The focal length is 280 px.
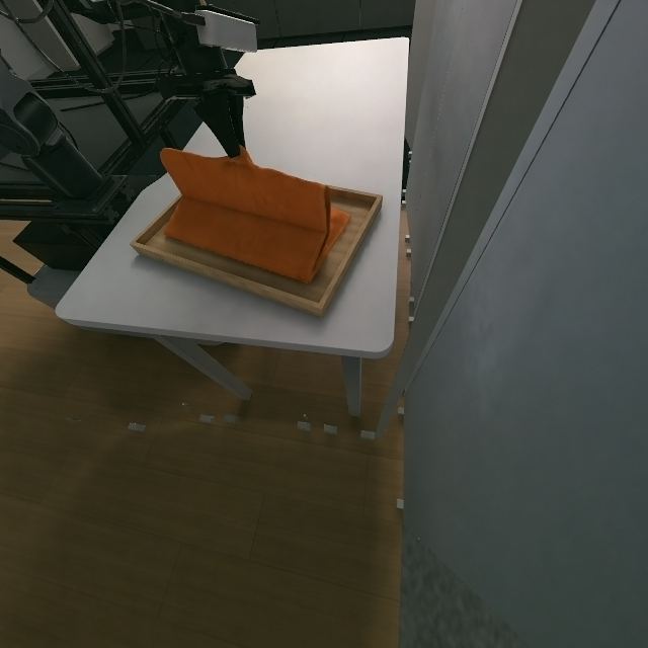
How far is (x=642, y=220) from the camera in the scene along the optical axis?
15.6 cm

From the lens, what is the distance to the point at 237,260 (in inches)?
19.58

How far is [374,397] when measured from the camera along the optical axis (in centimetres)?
109.9

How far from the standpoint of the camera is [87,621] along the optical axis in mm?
858

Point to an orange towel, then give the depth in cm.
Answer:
(259,235), 47.8 cm

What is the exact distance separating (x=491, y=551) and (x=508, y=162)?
37.6cm

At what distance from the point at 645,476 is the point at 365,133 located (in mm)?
765

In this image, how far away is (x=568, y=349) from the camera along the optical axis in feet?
0.68

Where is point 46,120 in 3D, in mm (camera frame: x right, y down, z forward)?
(-482, -352, 477)

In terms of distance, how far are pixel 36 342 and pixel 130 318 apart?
1.50 m

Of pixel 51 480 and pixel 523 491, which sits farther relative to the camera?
pixel 51 480

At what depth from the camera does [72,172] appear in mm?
522

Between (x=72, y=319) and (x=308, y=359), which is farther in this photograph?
(x=308, y=359)

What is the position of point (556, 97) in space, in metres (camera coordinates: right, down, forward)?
(0.210, -0.204, 0.249)

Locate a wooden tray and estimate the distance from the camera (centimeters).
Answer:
(156,225), 55.6 centimeters

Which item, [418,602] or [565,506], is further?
[418,602]

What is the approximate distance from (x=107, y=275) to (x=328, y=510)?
0.93 m

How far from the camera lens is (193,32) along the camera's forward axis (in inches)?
13.05

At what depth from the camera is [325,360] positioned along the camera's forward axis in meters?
1.20
